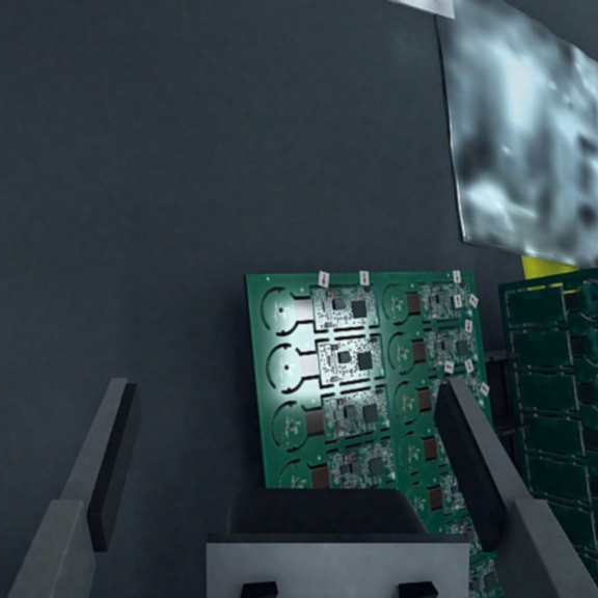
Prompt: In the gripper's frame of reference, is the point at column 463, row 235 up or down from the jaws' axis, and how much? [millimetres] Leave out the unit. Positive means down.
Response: 33

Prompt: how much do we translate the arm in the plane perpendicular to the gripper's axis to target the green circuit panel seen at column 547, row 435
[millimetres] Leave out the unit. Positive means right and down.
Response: 135, 100

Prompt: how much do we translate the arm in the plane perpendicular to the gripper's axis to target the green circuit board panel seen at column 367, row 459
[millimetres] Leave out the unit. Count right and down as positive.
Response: 35, 68

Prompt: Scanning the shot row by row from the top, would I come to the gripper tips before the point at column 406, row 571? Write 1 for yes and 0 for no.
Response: 1

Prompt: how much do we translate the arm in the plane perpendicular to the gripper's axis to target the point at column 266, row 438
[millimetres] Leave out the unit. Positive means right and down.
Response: -5, 42

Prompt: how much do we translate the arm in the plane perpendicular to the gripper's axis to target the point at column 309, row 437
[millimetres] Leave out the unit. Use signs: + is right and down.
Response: 11, 50

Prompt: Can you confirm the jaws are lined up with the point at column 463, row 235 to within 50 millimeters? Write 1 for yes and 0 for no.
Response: 0

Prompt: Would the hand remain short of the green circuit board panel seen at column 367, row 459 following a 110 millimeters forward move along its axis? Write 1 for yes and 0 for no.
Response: 0

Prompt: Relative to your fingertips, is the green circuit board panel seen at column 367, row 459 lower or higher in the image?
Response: lower

